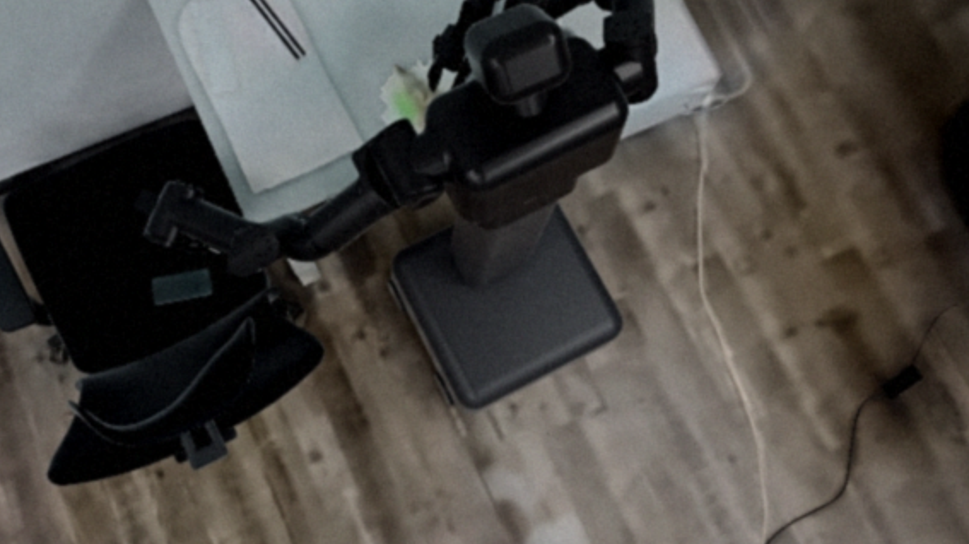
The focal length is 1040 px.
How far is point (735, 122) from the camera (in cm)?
311.0
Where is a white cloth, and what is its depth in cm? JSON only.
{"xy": [236, 23], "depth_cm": 223.4}
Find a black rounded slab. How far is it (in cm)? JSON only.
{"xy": [190, 283], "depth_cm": 236.1}
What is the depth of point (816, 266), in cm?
299.2
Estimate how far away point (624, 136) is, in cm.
302.9
